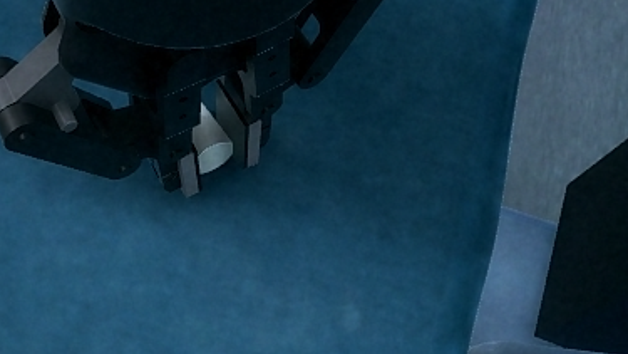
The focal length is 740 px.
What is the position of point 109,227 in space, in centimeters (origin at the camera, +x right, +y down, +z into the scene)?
(-7.9, 2.0, 28.2)

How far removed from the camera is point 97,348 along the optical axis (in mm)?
265

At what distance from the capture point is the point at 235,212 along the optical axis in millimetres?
292

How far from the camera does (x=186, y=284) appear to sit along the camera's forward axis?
0.914ft

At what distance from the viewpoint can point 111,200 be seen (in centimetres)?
28.6

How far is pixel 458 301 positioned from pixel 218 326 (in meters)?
0.090

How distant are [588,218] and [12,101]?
523 mm

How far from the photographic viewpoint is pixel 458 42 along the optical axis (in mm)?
334

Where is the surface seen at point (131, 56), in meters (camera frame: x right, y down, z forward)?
(-0.047, -0.031, 0.187)

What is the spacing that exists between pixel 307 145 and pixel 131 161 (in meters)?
0.093

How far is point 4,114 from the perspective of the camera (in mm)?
184

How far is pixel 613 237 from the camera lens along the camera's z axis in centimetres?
56.3

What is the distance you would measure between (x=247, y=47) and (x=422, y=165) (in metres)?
0.122

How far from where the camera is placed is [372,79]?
0.322 m

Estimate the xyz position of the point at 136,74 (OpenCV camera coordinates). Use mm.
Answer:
(-48, -28, 195)

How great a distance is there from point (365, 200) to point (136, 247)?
0.092 m

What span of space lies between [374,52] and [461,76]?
0.123ft

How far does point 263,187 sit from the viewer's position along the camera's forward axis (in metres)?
0.297
